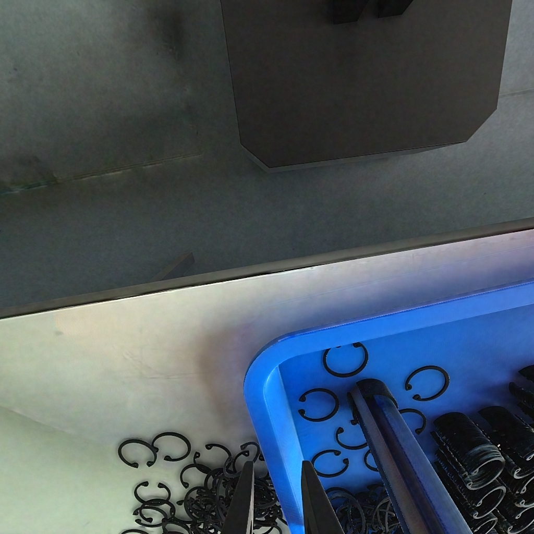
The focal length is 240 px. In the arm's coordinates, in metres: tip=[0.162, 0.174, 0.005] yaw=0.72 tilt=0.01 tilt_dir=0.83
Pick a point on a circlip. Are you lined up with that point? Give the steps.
Circlip: at (147, 445)
Where the gripper would land: (272, 360)
Gap right in the picture: about -0.112 m
Gap up in the picture: about -0.116 m
Picture right, in the arm's axes = (cos(yaw), sin(yaw)) = (cos(0.72), sin(0.72)) = (0.752, 0.659)
Picture up, in the arm's axes = (-sin(yaw), cos(yaw)) = (-0.659, 0.752)
Move = gap right * picture right + gap up * picture up = -0.112 * (0.752, 0.659) + (-0.116) * (-0.659, 0.752) = (-0.008, -0.161) m
Target = tip + move = (0.162, 0.174) + (-0.008, -0.161) = (0.154, 0.013) m
Length of the move = sqrt((-0.008)^2 + (-0.161)^2) = 0.161 m
Lined up (within 0.02 m)? 0.161 >= 0.02, so no
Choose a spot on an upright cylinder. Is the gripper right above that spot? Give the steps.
Upright cylinder: at (423, 516)
Where the gripper would land: (272, 360)
Gap right in the picture: about 0.076 m
Gap up in the picture: about -0.050 m
Picture right, in the arm's axes = (cos(yaw), sin(yaw)) = (cos(0.72), sin(0.72)) = (0.752, 0.659)
Picture up, in the arm's axes = (-sin(yaw), cos(yaw)) = (-0.659, 0.752)
Move = gap right * picture right + gap up * picture up = 0.076 * (0.752, 0.659) + (-0.050) * (-0.659, 0.752) = (0.090, 0.012) m
Target = tip + move = (0.162, 0.174) + (0.090, 0.012) = (0.252, 0.186) m
Length of the move = sqrt(0.090^2 + 0.012^2) = 0.091 m
Lined up (within 0.02 m)? 0.091 >= 0.02, so no
